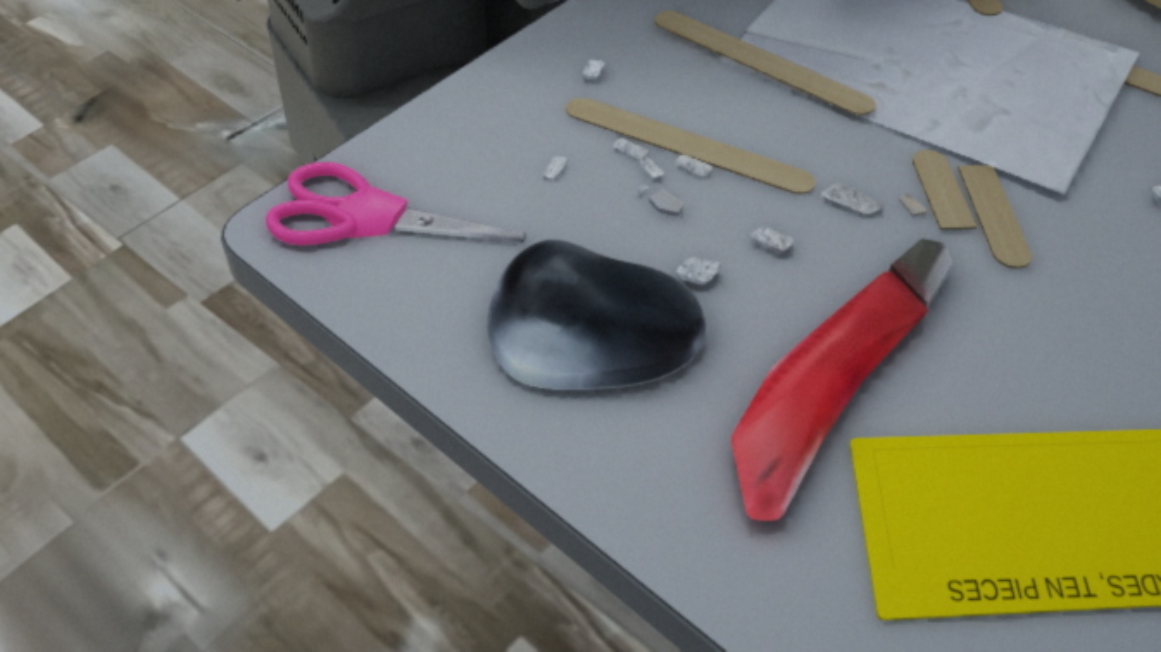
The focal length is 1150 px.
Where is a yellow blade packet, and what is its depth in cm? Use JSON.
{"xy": [1080, 501], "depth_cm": 48.8}
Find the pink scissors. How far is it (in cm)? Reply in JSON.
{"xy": [361, 219], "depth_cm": 60.9}
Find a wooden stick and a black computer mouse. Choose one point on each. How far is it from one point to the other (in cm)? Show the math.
Wooden stick: at (813, 81), depth ≈ 68.7 cm
Black computer mouse: at (649, 326), depth ≈ 53.2 cm
Offset across the image ≈ 17.9 cm
Depth offset = 68.7 - 53.2 = 15.5 cm
Distance = sqrt(offset across the image^2 + depth offset^2) = sqrt(17.9^2 + 15.5^2) = 23.7 cm
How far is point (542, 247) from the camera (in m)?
0.56
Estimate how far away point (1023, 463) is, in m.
0.50
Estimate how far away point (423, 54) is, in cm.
131.1
